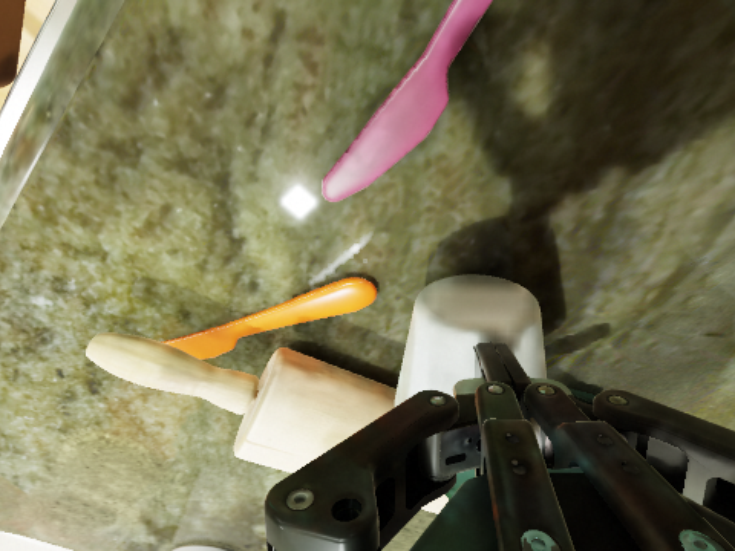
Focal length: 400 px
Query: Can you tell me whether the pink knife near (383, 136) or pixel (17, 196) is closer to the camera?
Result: The pink knife near (383, 136), by the look of it.
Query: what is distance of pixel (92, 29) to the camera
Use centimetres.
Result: 16.2 centimetres.
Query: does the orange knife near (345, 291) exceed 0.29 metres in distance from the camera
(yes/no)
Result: no
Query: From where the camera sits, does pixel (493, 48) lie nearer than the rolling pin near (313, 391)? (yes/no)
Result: yes
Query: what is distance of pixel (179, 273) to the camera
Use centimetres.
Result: The camera is 22.8 centimetres from pixel (179, 273).
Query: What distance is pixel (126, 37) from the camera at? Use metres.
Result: 0.162 metres, roughly.
